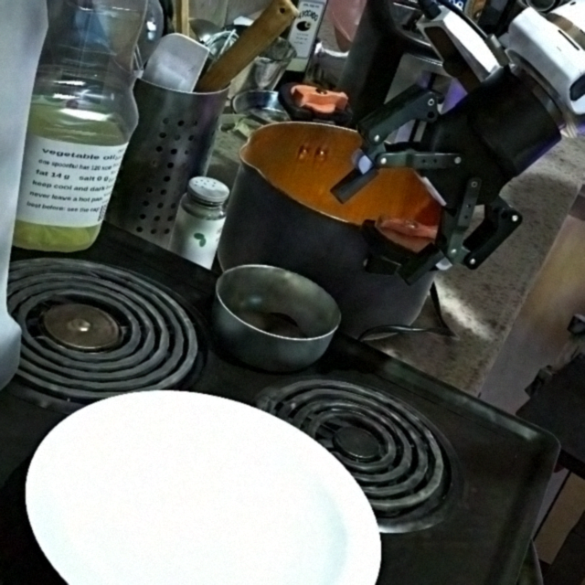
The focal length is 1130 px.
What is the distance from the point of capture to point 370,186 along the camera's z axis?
1241mm

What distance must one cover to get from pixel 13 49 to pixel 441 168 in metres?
0.347

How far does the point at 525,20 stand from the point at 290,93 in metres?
0.447

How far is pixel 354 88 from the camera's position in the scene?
141.4cm

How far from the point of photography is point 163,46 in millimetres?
1033

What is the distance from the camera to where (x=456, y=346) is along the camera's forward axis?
116.0 cm

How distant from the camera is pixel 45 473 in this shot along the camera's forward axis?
716 mm

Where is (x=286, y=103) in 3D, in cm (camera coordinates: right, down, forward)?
(-0.6, -20.0, 119.3)

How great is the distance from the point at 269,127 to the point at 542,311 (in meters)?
0.793

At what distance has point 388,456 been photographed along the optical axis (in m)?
0.873

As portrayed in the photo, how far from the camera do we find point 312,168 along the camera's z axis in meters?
1.234

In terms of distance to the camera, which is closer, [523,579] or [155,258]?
[523,579]

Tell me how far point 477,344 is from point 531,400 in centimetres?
11.5

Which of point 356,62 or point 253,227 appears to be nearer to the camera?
point 253,227

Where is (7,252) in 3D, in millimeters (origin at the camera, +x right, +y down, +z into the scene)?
(-186, -26, 737)

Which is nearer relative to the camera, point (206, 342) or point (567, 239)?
point (206, 342)

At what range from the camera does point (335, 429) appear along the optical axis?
93.5cm

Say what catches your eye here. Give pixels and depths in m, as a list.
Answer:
- wooden utensil (220, 71): 1.057 m
- small round metal container (238, 307): 1.005 m
- spice shaker (205, 207): 1.057 m
